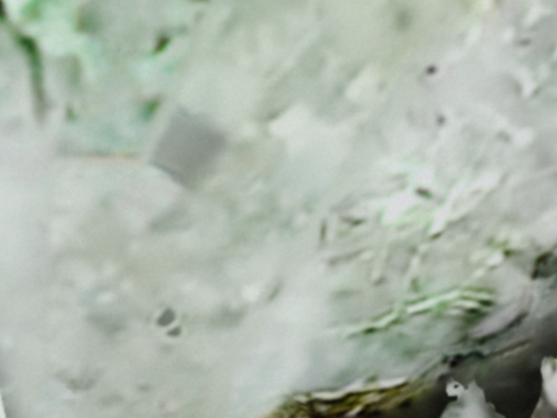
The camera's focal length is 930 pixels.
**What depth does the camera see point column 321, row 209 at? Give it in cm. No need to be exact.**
20 centimetres

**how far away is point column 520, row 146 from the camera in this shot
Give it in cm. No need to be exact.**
20 centimetres

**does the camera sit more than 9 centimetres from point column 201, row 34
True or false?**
true

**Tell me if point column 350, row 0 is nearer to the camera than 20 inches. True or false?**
true

